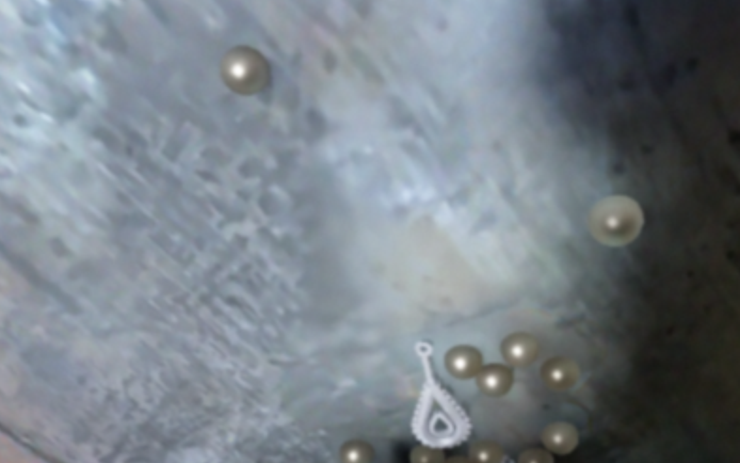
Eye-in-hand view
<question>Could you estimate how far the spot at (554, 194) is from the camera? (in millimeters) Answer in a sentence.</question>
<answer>Seen from the camera, the spot at (554, 194) lies at a depth of 84 mm.</answer>
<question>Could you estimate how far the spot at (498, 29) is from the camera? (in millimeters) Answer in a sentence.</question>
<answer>Seen from the camera, the spot at (498, 29) lies at a depth of 74 mm.</answer>
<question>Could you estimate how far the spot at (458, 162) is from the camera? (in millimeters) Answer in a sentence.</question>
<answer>Seen from the camera, the spot at (458, 162) lies at a depth of 84 mm.</answer>
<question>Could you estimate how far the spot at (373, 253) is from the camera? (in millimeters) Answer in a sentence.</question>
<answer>Seen from the camera, the spot at (373, 253) lies at a depth of 93 mm.</answer>
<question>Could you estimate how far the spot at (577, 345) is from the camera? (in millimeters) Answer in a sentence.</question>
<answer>Seen from the camera, the spot at (577, 345) lies at a depth of 97 mm.</answer>
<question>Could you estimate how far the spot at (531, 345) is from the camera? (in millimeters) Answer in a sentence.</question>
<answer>Seen from the camera, the spot at (531, 345) lies at a depth of 95 mm.</answer>
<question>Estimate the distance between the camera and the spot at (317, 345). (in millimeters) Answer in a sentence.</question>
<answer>Looking through the camera, the spot at (317, 345) is about 104 mm away.</answer>
